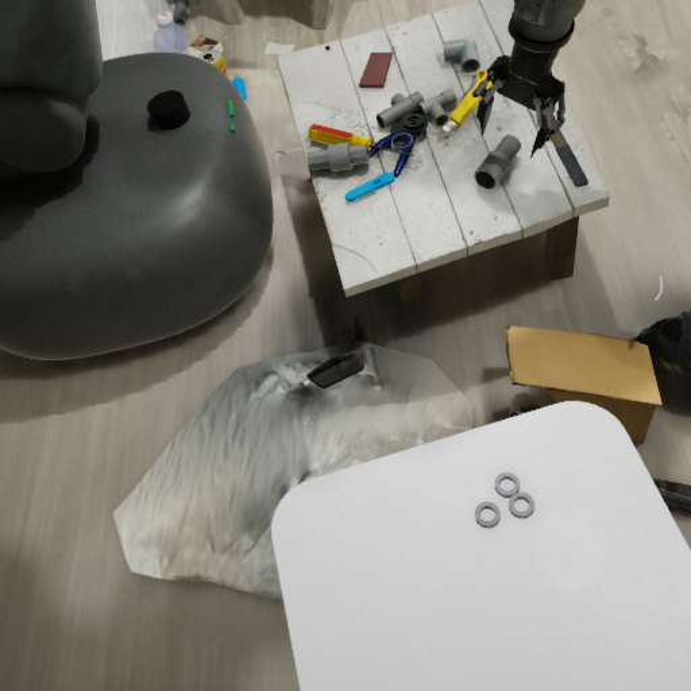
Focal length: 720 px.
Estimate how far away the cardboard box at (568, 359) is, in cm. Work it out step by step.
True size ≈ 21.4 cm
Opposite edges: (506, 331), (661, 402)
Size in the image = √((661 - 506)² + (402 - 331)²) = 170 px
Distance from the camera = focal length × true size / size in the image = 720 × 21.4 / 170 = 90.6 cm
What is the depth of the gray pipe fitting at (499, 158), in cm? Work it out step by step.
True size ≈ 8.2 cm
Opposite edges: (480, 185), (515, 137)
Size in the image = √((515 - 480)² + (185 - 137)²) = 59 px
Distance from the camera = focal length × true size / size in the image = 720 × 8.2 / 59 = 100.1 cm
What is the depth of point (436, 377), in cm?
109.9
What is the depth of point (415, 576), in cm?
73.4
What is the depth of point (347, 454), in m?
1.00
